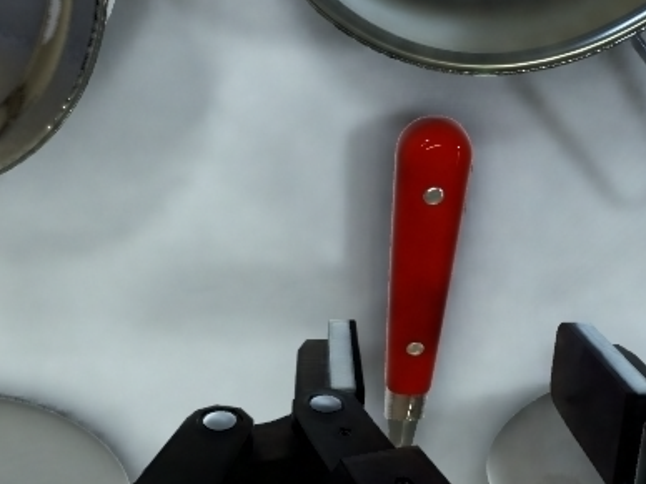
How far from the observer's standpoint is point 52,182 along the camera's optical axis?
175 millimetres

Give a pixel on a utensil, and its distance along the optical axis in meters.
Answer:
(417, 280), 0.177 meters

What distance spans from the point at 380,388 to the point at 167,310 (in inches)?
2.84

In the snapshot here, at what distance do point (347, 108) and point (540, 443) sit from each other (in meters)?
0.12

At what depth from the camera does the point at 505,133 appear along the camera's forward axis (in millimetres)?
168

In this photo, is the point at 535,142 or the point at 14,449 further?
the point at 14,449

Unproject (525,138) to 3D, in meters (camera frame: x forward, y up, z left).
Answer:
(0.169, 0.025, -0.050)

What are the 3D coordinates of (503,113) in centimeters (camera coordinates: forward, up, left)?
(16.5, 3.1, -4.3)

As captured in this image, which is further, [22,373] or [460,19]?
[22,373]

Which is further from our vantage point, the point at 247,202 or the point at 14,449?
the point at 14,449

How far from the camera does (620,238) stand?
0.19m

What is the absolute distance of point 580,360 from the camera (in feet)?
0.49

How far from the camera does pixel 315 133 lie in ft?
0.55

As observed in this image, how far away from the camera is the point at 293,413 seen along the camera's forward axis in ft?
0.38

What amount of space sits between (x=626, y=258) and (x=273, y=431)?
0.12m

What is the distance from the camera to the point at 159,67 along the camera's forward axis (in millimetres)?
157

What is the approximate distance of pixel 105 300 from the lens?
7.75 inches

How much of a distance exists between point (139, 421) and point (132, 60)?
0.13 metres
